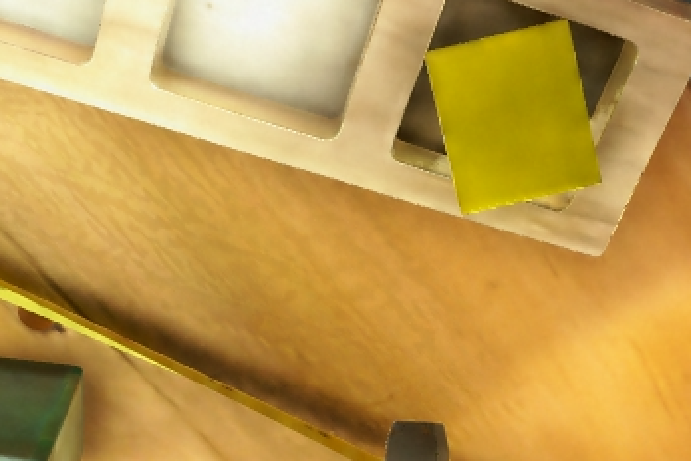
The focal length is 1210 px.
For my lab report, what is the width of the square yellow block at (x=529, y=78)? I'd say 0.028 m.
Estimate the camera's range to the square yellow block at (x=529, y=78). Maybe 0.231 m.
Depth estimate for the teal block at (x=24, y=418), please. Looks like 0.272 m.
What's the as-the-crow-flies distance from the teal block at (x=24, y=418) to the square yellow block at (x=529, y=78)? Roughly 0.134 m.
